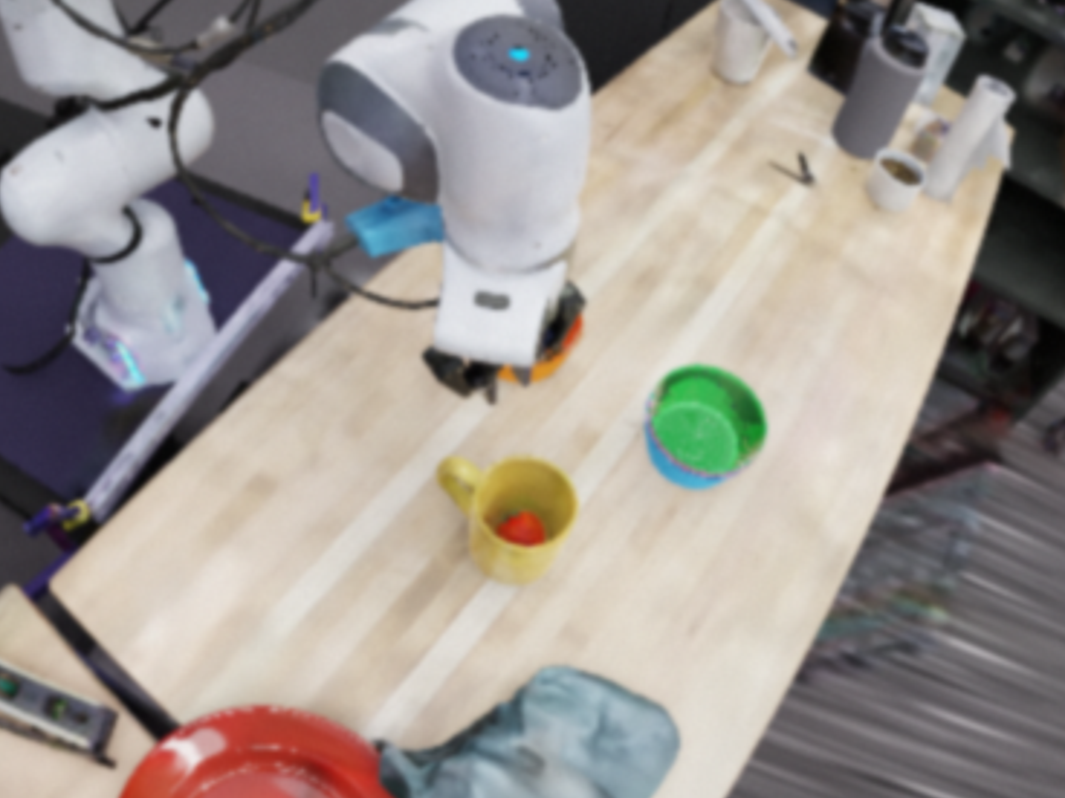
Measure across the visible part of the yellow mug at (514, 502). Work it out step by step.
Real size ≈ 10.7 cm
Opposite edges: (495, 460), (546, 571)
Apparent size = √((546 - 495)² + (571 - 460)²) = 122 px
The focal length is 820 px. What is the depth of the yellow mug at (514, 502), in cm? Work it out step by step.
Distance = focal length × real size / apparent size = 820 × 10.7 / 122 = 71.9 cm
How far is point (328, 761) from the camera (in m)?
0.595
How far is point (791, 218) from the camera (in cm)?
104.8
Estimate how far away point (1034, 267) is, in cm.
188.1
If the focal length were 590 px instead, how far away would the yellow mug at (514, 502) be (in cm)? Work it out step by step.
Distance = focal length × real size / apparent size = 590 × 10.7 / 122 = 51.7 cm
